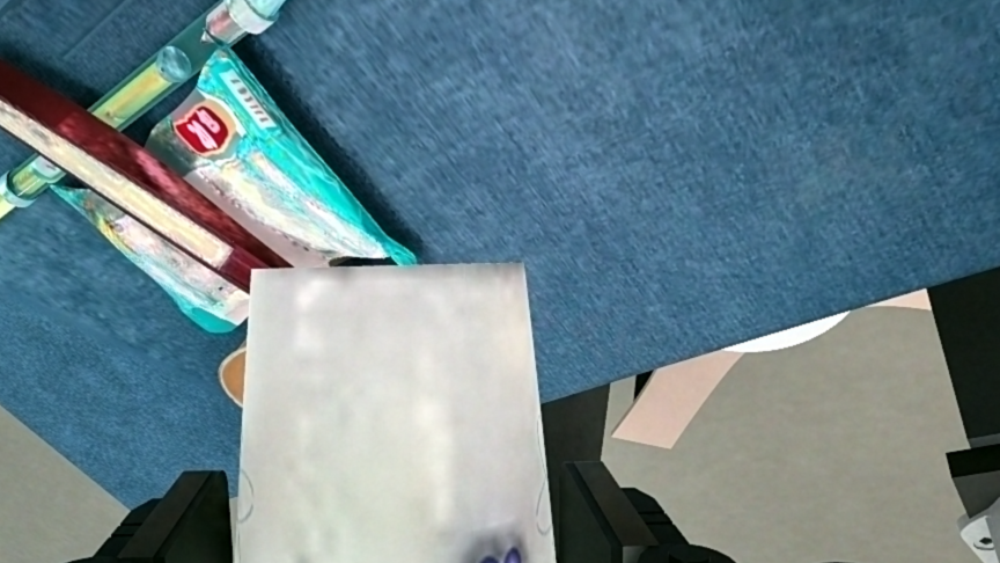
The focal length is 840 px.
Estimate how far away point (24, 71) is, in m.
0.56
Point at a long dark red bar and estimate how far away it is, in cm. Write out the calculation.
Location: (19, 114)
Opposite edges: (102, 197), (137, 144)
Size in pixels = √((137 - 102)² + (197 - 144)²) = 64 px
True size ≈ 4.1 cm
Distance from the camera = focal length · true size / size in pixels = 840 · 4.1 / 64 = 53.8 cm
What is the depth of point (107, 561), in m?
0.11
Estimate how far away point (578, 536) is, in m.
0.14
